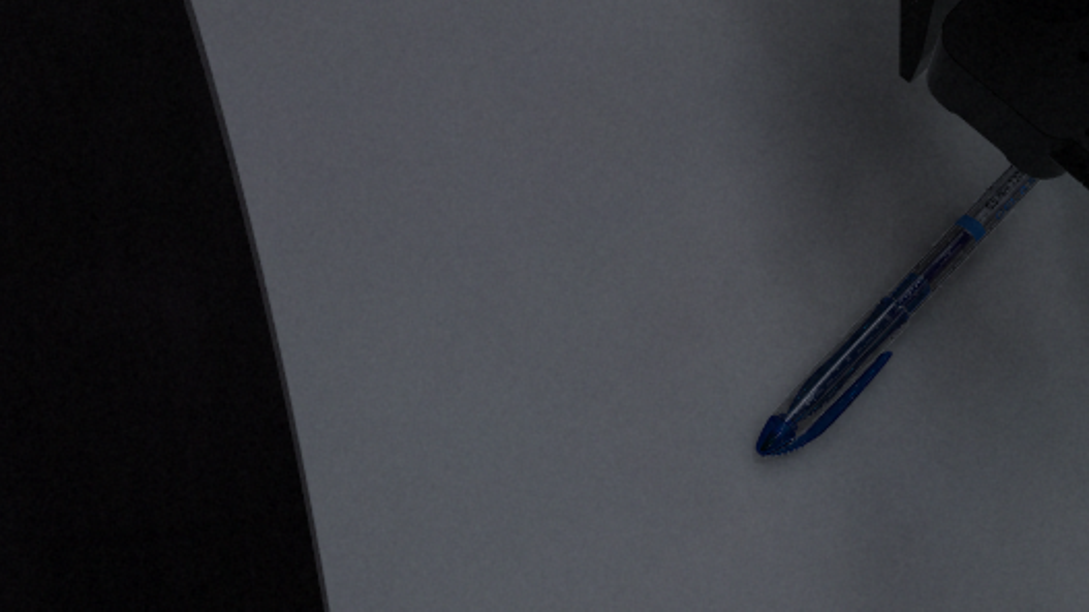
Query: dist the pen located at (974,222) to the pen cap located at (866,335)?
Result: 53 mm
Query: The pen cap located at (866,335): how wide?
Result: 16 mm
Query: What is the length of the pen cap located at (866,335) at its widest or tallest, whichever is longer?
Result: 63 mm
